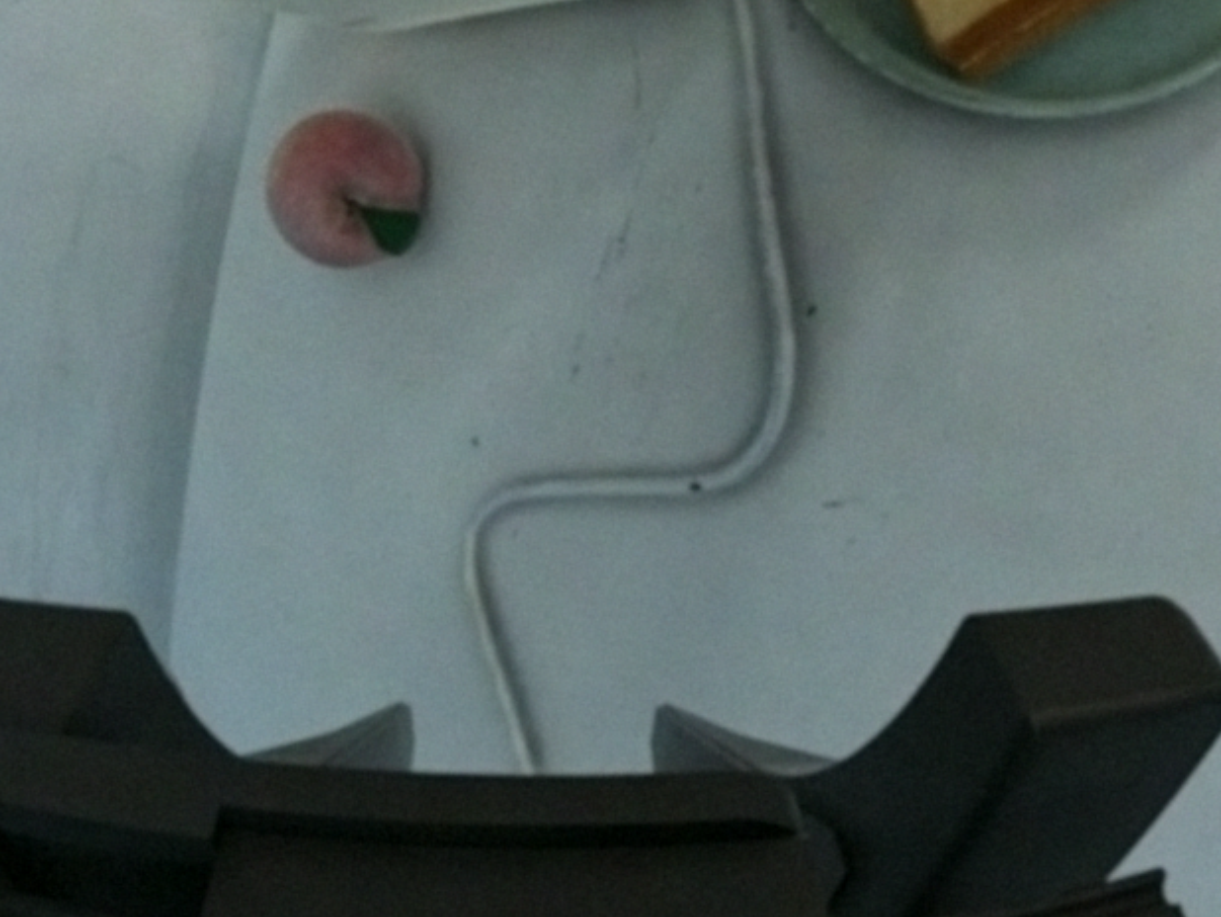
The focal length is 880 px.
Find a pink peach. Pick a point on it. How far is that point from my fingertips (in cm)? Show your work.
Where the fingertips would meet: at (532, 722), depth: about 15.7 cm
Pink peach: at (368, 186), depth: about 38.6 cm
Forward = object depth - fingertip depth = 38.6 - 15.7 = 22.9 cm
Right of the fingertips: about -6.6 cm
Down from the fingertips: about -15.6 cm
Distance = sqrt(forward^2 + right^2 + down^2) = sqrt(22.9^2 + (-6.6)^2 + (-15.6)^2) = 28.5 cm
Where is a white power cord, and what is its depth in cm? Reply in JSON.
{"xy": [769, 257], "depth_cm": 26.0}
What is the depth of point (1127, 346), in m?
0.189
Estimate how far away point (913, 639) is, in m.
0.238
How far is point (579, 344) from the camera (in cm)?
34.4
